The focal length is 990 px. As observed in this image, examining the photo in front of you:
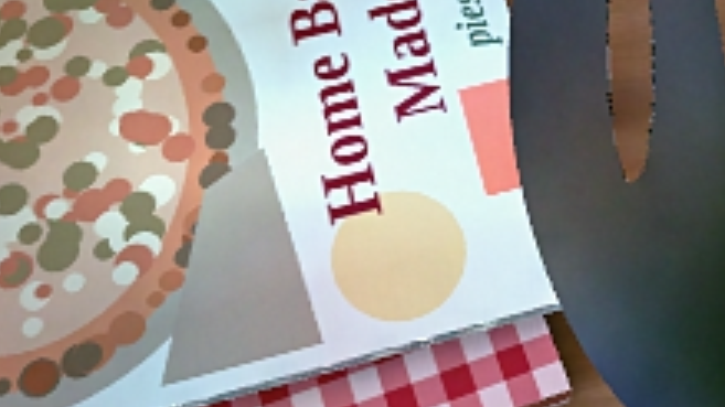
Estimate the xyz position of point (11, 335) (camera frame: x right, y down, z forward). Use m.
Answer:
(-0.110, 0.042, 0.344)

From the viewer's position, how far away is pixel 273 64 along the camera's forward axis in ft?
1.200

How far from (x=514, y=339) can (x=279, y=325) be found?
76 mm

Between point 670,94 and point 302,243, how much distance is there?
21.9cm

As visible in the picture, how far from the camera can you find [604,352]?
131mm

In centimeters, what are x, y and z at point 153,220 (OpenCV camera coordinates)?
(-6.8, 0.5, 35.0)

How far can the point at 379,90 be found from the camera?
0.354 metres

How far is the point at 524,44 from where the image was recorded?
0.140 meters

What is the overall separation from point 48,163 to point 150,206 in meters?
0.041

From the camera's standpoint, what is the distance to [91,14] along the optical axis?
387 mm

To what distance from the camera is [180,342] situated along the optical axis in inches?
13.09

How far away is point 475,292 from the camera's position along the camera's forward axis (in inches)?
12.62

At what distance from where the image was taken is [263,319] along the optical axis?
33.0 cm

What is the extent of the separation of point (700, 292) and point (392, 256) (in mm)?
208

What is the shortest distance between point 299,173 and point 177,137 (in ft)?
0.151

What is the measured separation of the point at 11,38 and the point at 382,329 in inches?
7.04

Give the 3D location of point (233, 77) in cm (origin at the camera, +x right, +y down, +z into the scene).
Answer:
(-4.5, -4.5, 36.6)

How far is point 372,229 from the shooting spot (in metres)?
0.335
